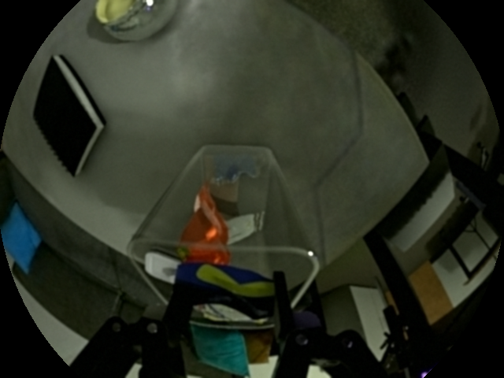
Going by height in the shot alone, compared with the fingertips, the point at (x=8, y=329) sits lower.
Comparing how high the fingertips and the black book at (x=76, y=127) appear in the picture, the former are lower.
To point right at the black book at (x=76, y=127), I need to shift 0.233 m to the left and 0.113 m up.
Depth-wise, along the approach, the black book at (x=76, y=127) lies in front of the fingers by 0.097 m.
